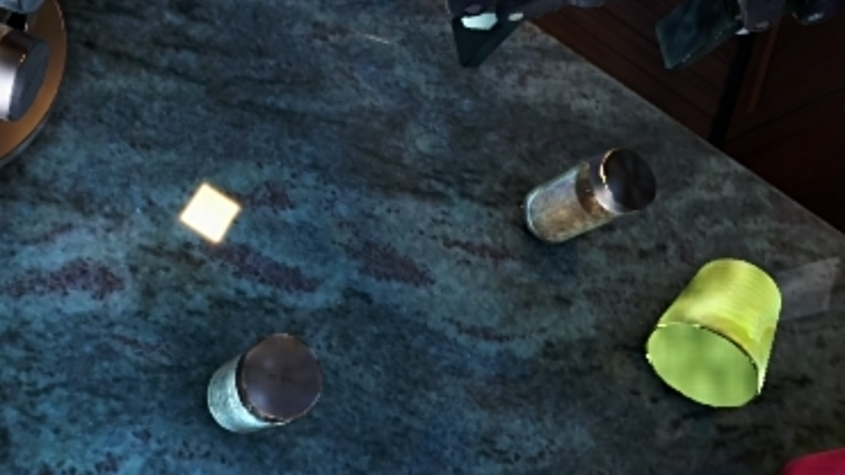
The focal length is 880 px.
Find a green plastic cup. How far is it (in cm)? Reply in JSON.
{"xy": [741, 316], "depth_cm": 59.7}
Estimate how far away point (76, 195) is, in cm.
55.6
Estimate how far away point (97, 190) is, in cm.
56.1
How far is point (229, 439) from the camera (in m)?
0.53
